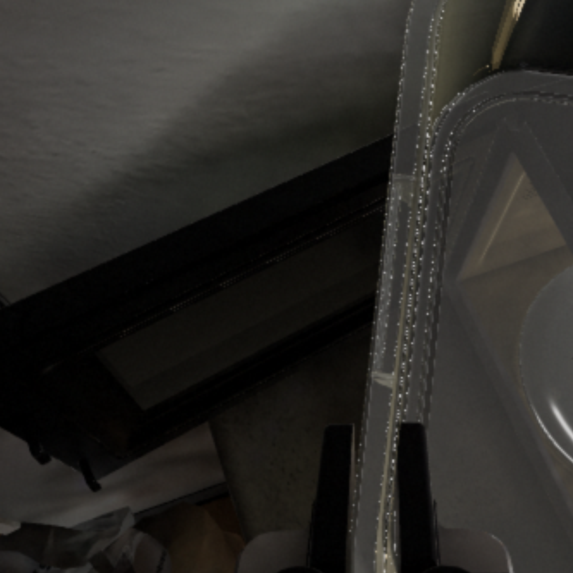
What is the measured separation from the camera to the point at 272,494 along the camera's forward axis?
22.98 inches

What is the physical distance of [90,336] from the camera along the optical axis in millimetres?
383

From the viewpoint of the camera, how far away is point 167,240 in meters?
0.391

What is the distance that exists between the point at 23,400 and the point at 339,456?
0.332 metres

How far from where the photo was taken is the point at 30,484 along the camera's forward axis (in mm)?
948

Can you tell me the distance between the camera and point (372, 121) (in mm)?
490

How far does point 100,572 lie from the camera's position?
1036 millimetres

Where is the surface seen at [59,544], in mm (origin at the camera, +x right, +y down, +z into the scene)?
(-373, 433, 1051)

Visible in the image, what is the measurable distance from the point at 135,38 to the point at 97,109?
0.053 m

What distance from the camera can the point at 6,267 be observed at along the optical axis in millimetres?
512

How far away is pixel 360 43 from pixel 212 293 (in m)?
0.187

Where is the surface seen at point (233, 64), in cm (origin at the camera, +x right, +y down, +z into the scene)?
(-2.9, -13.1, 41.1)

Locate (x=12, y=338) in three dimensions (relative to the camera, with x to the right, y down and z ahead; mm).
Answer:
(-145, 31, 364)

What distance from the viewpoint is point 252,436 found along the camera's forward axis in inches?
24.11

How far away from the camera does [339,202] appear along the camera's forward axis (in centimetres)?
40.2

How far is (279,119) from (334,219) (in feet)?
0.298

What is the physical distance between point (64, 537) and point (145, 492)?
0.183m
